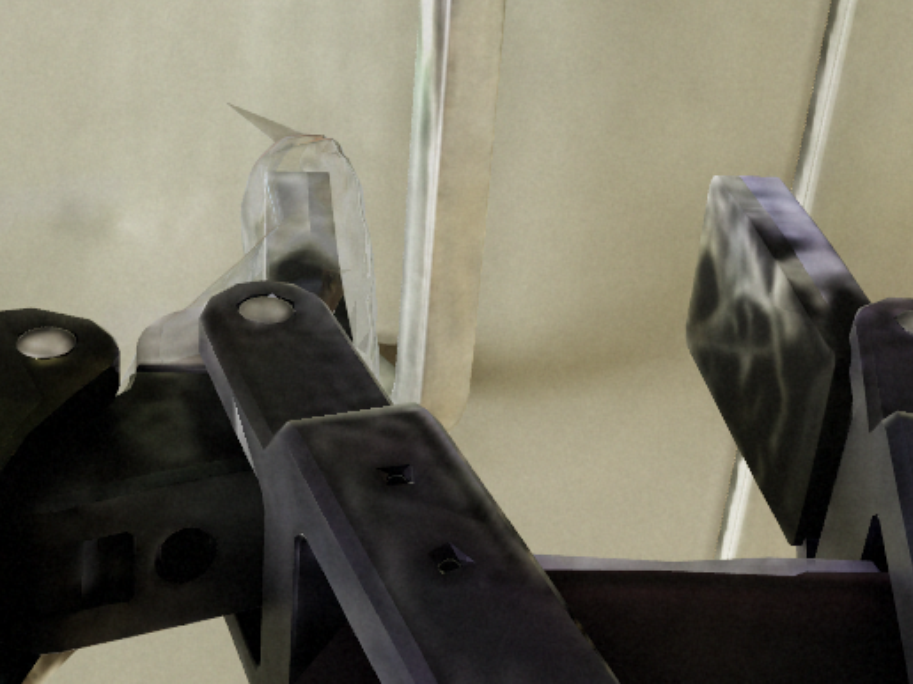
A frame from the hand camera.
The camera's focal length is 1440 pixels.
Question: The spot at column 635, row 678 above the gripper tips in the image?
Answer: no

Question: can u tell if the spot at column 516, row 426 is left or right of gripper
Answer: right

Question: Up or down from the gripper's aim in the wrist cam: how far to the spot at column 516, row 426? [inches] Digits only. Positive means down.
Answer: +2.9

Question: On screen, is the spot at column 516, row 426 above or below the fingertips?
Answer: below

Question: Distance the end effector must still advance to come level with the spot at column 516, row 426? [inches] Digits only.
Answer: 2.5

